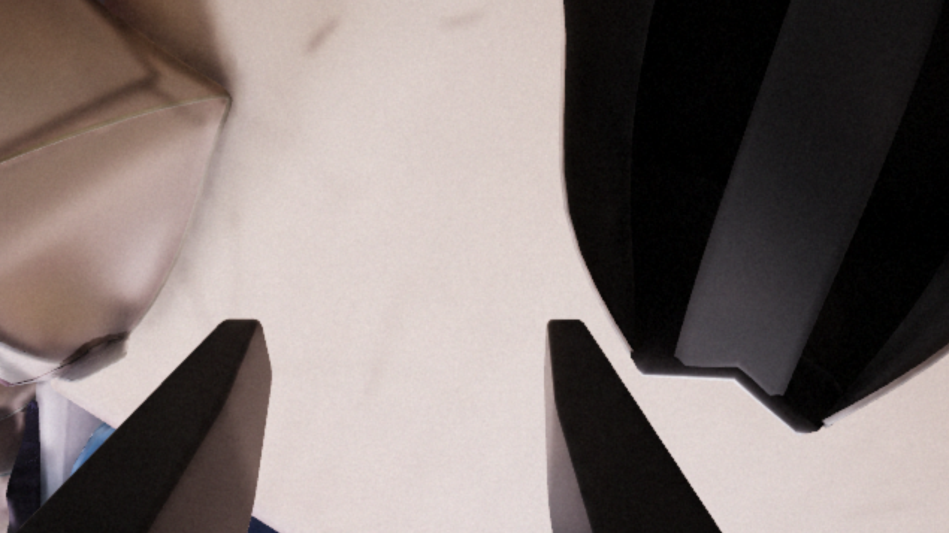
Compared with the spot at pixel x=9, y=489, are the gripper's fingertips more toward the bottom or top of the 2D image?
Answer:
The gripper's fingertips are nearer the top of the 2D image than the spot at pixel x=9, y=489.
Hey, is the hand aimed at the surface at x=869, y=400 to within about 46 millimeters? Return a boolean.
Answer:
False
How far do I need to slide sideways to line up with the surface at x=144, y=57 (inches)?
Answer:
Something like 5 inches to the left.
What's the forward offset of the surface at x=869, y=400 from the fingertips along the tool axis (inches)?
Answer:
Close to 2 inches.
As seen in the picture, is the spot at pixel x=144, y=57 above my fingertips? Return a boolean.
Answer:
True.
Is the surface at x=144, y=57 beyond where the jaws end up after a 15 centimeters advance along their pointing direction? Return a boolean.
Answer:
True
